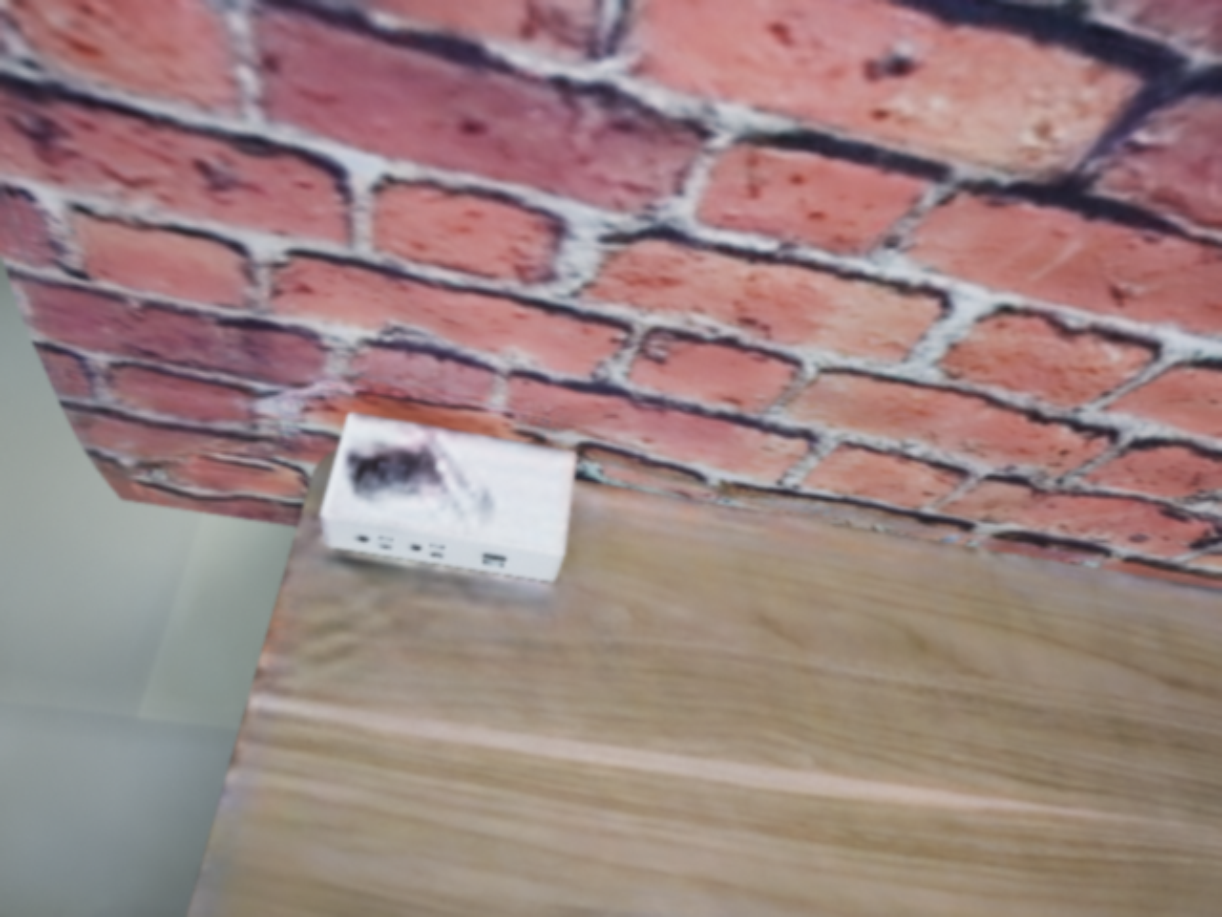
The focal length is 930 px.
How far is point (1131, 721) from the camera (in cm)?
61.1
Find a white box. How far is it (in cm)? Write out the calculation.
Pixel: (409, 465)
Edge pixels: (330, 478), (568, 516)
Apparent size = sqrt((568 - 330)^2 + (516 - 478)^2) = 241 px
Real size ≈ 13.8 cm
Depth = focal length * real size / apparent size = 930 * 13.8 / 241 = 53.3 cm
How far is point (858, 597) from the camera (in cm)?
61.4
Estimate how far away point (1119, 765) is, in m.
0.595
